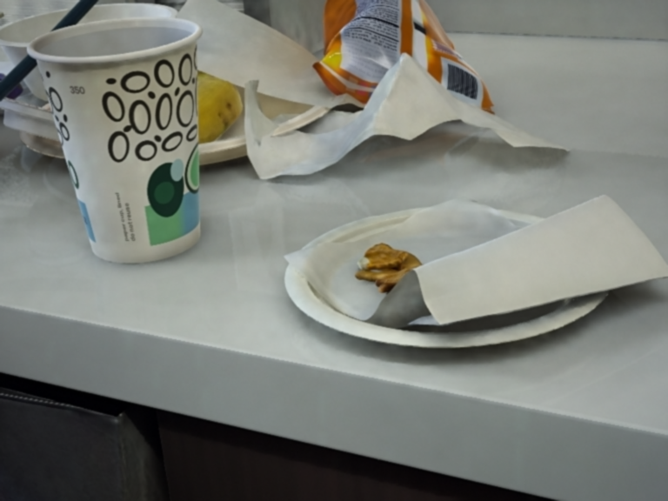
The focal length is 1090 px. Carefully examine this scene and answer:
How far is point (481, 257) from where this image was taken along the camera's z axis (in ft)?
1.455

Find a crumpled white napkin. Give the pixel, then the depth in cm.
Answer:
(401, 115), 64.5 cm

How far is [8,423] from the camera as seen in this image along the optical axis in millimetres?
564

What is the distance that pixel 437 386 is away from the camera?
0.439m

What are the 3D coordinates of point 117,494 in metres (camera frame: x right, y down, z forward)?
(-0.109, 0.123, 0.550)

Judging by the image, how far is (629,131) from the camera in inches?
28.05

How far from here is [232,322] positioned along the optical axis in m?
0.504

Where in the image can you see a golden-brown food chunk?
[374,261]

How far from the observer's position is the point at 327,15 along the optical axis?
0.823 meters

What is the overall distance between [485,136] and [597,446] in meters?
0.344

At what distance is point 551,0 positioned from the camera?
0.952 meters

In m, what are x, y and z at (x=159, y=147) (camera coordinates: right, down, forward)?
(-0.088, -0.052, 0.547)

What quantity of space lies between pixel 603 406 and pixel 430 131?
35.6 centimetres

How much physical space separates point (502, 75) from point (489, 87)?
3.5 cm

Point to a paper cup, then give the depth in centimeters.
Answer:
(134,142), 54.0 centimeters

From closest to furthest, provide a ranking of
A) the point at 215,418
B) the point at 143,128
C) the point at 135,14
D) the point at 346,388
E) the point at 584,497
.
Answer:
1. the point at 584,497
2. the point at 346,388
3. the point at 215,418
4. the point at 143,128
5. the point at 135,14

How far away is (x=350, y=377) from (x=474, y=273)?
6.8cm

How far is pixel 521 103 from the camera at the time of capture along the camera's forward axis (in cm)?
78.6

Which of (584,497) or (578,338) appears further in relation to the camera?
(578,338)

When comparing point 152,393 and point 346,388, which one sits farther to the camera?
point 152,393
